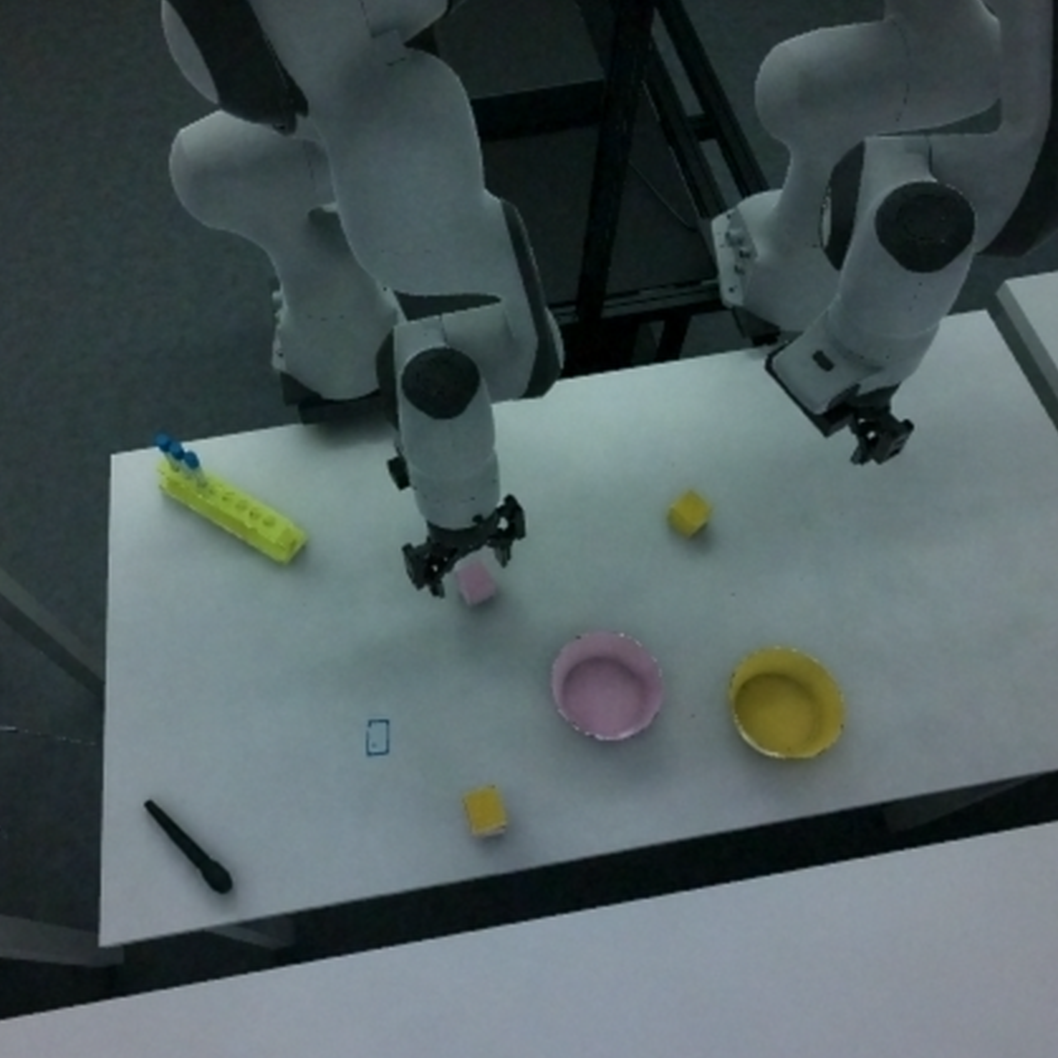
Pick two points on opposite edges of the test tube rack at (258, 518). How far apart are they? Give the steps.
True size ≈ 20.3 cm
Edge pixels: (159, 464), (297, 549)
Apparent size = √((297 − 159)² + (549 − 464)²) = 162 px
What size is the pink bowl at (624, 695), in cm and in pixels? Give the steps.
True size ≈ 11.5 cm
Edge pixels: (582, 636), (631, 734)
Apparent size = √((631 − 582)² + (734 − 636)²) = 110 px
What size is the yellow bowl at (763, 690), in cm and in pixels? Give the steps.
True size ≈ 11.4 cm
Edge pixels: (730, 701), (842, 701)
Apparent size = 842 − 730 = 112 px
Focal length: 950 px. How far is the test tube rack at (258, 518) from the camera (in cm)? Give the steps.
Distance from the camera = focal length × true size ÷ apparent size = 950 × 20.3 ÷ 162 = 119.0 cm
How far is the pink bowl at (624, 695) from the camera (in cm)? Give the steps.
Distance from the camera = focal length × true size ÷ apparent size = 950 × 11.5 ÷ 110 = 99.3 cm
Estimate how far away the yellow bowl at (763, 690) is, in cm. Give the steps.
Distance from the camera = focal length × true size ÷ apparent size = 950 × 11.4 ÷ 112 = 96.7 cm
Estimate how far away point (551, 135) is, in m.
1.515
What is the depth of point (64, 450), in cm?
215.3
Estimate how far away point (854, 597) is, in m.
1.100
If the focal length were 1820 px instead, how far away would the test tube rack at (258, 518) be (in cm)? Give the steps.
Distance from the camera = focal length × true size ÷ apparent size = 1820 × 20.3 ÷ 162 = 228.1 cm
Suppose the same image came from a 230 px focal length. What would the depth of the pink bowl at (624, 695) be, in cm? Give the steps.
Distance from the camera = focal length × true size ÷ apparent size = 230 × 11.5 ÷ 110 = 24.0 cm
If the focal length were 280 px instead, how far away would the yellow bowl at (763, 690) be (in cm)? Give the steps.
Distance from the camera = focal length × true size ÷ apparent size = 280 × 11.4 ÷ 112 = 28.5 cm
